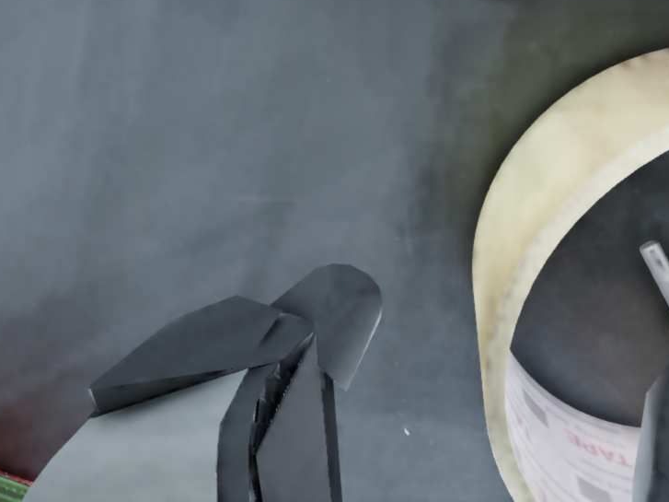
Measured at the fingertips, my distance to pixel column 508, row 118 is 6 cm.
Measured from the fingertips, pixel column 527, row 421 is 4 cm away.
